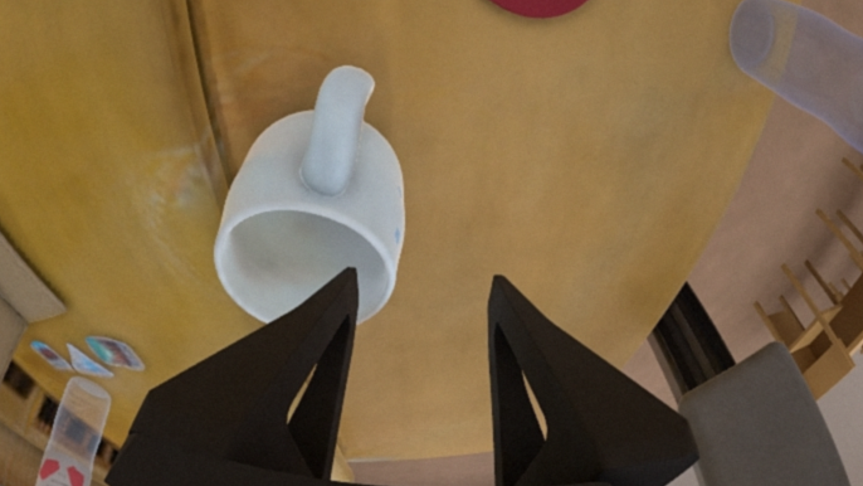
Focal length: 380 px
Query: Teleop check — nudging the hand 40 mm forward, would it still be short of the sticker @ 101,345? Write 1 for yes and 0 for no.
Result: 1
Query: How far to the left or right of where the gripper is pointing is the surface at 659,110, in millimetres? Tell me briefly.
Result: 168 mm to the right, more or less.
Query: What direction, left or right, puts the gripper in line with the sticker @ 101,345? Tell me briefly.
Result: Left, as far as I can tell.
Query: Compare the white mug @ 312,178 and the translucent water bottle @ 793,61: which is nearer the fingertips? Answer in a sentence.
Result: The white mug is the closer one.
Query: How long is a straight line from the fingertips to the surface at 169,63, in millimetres? Answer in a sentence.
Result: I'd put it at 153 mm.
Query: What is the forward (approach-axis) distance from the jaw tips to the surface at 659,110, in millimetres? Tell me briefly.
Result: 163 mm more.
